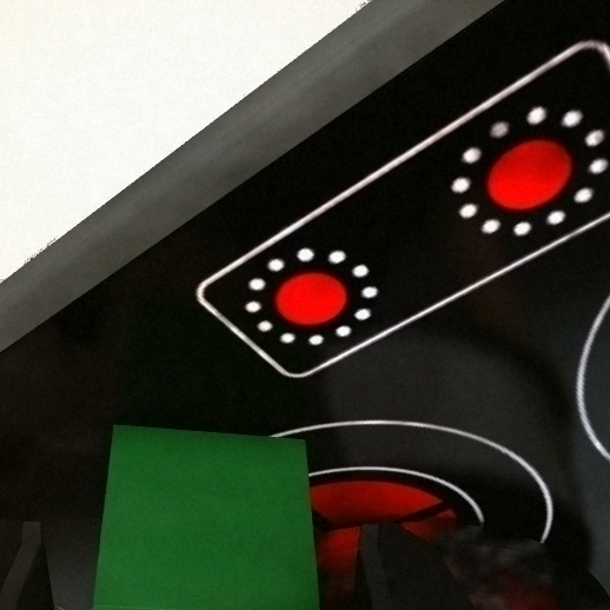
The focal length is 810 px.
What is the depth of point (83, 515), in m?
0.177
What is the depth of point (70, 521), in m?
0.179
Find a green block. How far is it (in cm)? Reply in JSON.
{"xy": [184, 530], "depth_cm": 14.0}
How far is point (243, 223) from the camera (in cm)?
11.9
